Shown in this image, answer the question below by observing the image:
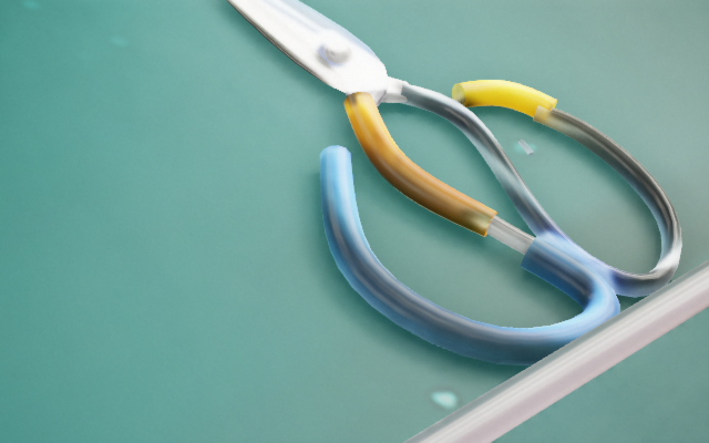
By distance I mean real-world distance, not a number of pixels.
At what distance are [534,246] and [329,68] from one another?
0.296 ft

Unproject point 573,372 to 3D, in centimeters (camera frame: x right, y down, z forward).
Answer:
(5.0, 3.5, 42.4)

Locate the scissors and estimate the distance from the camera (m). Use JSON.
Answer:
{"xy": [337, 59], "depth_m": 0.556}

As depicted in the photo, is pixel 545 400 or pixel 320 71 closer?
pixel 545 400

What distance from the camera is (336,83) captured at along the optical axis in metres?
0.555

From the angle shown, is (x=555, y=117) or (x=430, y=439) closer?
(x=430, y=439)

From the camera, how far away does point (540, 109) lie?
0.567 meters

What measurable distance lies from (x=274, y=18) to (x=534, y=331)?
0.468ft

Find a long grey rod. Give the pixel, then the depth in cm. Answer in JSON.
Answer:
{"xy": [584, 359], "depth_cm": 42.7}

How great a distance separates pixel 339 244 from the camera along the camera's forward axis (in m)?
0.499

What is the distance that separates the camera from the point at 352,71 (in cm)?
55.4

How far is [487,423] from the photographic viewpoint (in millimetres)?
406

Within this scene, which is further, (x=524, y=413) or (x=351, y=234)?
(x=351, y=234)

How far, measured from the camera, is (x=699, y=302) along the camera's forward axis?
0.454 m

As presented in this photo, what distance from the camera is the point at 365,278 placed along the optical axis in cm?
49.1

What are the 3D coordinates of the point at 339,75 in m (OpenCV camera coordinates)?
(-0.004, -0.043, 0.554)

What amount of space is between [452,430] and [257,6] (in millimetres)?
212

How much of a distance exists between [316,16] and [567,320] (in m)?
0.135

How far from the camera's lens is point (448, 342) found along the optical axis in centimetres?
48.5
